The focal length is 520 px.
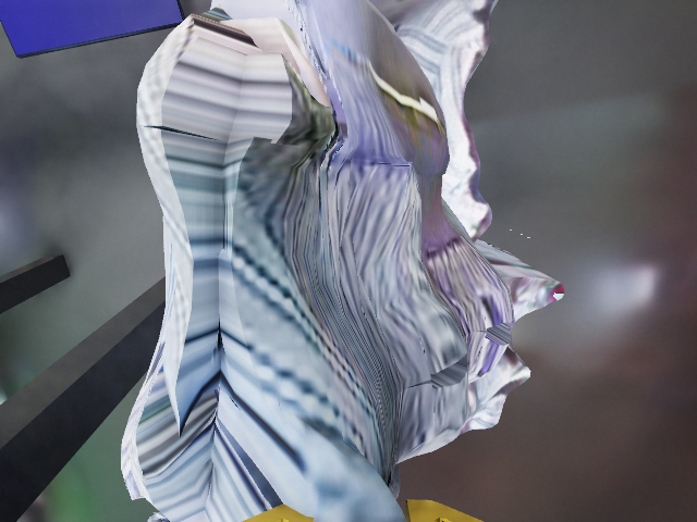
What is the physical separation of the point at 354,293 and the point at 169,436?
49 millimetres

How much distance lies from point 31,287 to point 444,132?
0.875 meters

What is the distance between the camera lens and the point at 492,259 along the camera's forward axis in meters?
0.544

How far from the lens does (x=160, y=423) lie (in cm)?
10.0

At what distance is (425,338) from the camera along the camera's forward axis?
123 mm

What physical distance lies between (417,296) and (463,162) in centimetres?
29.9

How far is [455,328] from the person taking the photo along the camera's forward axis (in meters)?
0.130

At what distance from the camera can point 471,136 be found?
0.395m

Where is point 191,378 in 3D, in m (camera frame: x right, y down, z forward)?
(-0.028, 0.021, 0.091)

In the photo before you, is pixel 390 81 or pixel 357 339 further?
pixel 390 81

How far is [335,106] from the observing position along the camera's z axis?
10.9 cm

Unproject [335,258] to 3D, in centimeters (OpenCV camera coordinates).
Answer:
(-0.3, -0.1, 11.5)

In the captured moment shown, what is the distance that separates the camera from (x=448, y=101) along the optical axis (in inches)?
15.33

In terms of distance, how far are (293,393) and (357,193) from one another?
47 mm

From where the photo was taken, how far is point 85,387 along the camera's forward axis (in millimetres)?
372

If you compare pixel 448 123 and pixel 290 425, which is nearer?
pixel 290 425

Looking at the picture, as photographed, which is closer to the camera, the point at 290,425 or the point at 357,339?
the point at 290,425

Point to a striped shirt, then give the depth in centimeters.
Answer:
[347,266], 11.7 centimeters
